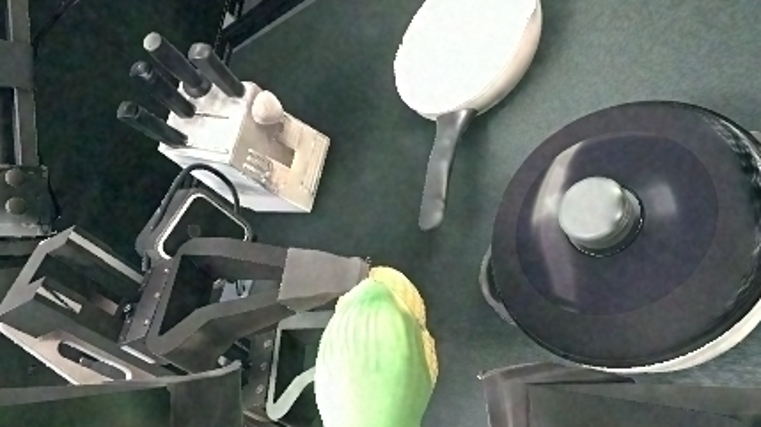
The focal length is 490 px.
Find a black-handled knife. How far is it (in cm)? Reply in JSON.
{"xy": [167, 137], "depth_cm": 36.3}
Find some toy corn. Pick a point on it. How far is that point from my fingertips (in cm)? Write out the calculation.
Where the fingertips would meet: pixel (364, 392), depth ≈ 10.3 cm
Toy corn: pixel (375, 321), depth ≈ 14.9 cm
Ahead = object depth − fingertip depth = 14.9 − 10.3 = 4.6 cm
Right of the fingertips ≈ -0.2 cm
Down from the fingertips ≈ -0.9 cm
Total distance = √(ahead² + right² + down²) = √(4.6² + (-0.2)² + (-0.9)²) = 4.7 cm
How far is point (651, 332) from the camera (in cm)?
18.2
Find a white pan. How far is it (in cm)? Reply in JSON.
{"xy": [462, 55], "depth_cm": 38.9}
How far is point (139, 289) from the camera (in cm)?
19.9
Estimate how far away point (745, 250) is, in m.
0.172
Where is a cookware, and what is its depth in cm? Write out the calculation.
Location: (641, 188)
Edge pixels: (640, 100), (640, 366)
Span in pixels = 366 − 100 = 266 px
Actual span ≈ 11.2 cm
Distance = focal length × actual span ÷ span in pixels = 490 × 11.2 ÷ 266 = 20.6 cm
